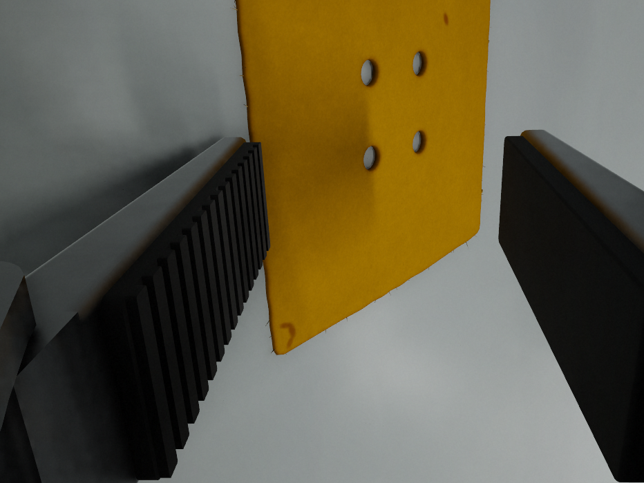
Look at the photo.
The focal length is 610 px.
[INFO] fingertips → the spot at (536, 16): 12.4 cm
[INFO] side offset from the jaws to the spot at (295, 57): Left by 1.8 cm
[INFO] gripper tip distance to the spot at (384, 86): 4.3 cm
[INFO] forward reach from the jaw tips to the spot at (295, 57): 1.9 cm
